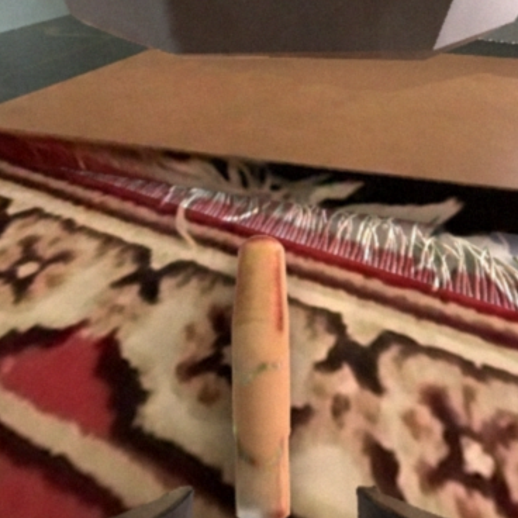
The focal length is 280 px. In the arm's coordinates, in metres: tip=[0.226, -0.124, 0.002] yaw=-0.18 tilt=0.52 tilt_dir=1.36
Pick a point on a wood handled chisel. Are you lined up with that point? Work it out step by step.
Wood handled chisel: at (268, 470)
Going straight down, the gripper lands at: (273, 510)
Gap right in the picture ~ -0.002 m
Gap up in the picture ~ 0.010 m
Picture right, in the arm's axes = (cos(yaw), sin(yaw)) = (cos(-0.18), sin(-0.18)) = (0.984, -0.179)
Picture up, in the arm's axes = (-sin(yaw), cos(yaw)) = (0.179, 0.984)
Move = gap right * picture right + gap up * picture up = -0.002 * (0.984, -0.179) + 0.010 * (0.179, 0.984) = (0.000, 0.010) m
Target = tip + move = (0.226, -0.124) + (0.000, 0.010) = (0.226, -0.114) m
Distance to move = sqrt(0.000**2 + 0.010**2) = 0.010 m
Lined up (within 0.02 m)? 0.010 < 0.02, so yes
